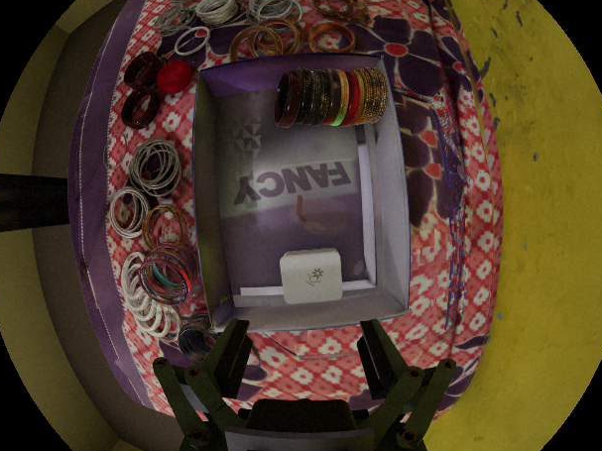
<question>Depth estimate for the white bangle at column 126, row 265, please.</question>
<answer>Approximately 0.263 metres.</answer>
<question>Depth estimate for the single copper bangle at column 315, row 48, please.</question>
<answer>Approximately 0.231 metres.</answer>
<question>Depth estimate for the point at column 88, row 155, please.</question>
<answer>Approximately 0.261 metres.</answer>
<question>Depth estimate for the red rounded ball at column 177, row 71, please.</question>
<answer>Approximately 0.215 metres.</answer>
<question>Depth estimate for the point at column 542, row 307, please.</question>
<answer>Approximately 0.148 metres.</answer>
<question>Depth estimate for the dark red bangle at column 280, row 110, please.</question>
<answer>Approximately 0.244 metres.</answer>
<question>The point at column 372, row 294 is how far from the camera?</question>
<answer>Roughly 0.257 metres.</answer>
